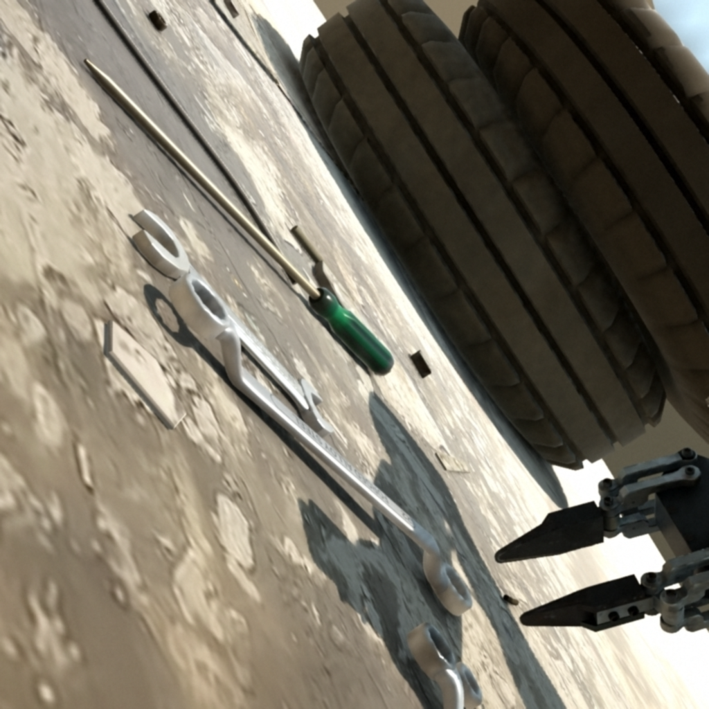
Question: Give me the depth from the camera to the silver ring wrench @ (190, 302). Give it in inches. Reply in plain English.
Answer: The silver ring wrench @ (190, 302) appears at a camera distance of 17.2in.

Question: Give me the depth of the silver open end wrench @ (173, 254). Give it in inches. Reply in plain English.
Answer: The silver open end wrench @ (173, 254) appears at a camera distance of 19.5in.

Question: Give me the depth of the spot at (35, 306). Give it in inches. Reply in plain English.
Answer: The spot at (35, 306) appears at a camera distance of 13.2in.

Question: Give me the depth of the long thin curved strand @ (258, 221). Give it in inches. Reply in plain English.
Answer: The long thin curved strand @ (258, 221) appears at a camera distance of 29.3in.

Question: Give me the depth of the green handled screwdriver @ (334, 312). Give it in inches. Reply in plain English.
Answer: The green handled screwdriver @ (334, 312) appears at a camera distance of 29.6in.

